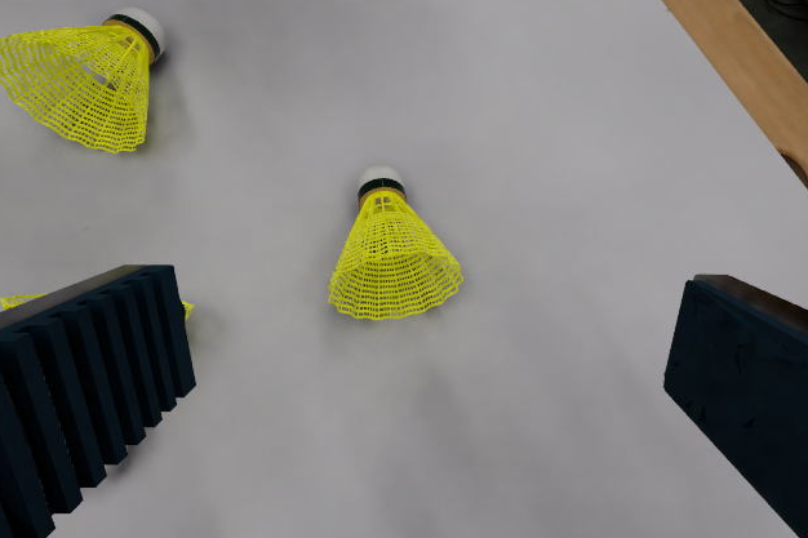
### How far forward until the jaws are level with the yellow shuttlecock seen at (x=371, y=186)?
about 5.9 in

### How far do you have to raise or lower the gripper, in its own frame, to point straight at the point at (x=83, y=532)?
5.2 in down

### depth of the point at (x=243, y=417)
about 7.9 in

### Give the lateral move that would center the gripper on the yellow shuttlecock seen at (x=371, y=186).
1.3 in to the left

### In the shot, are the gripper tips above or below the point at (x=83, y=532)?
above

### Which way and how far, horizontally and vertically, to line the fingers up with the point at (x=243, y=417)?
3.7 in to the left, 3.8 in down

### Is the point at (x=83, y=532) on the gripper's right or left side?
left

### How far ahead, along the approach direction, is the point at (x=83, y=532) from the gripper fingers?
about 2.7 in

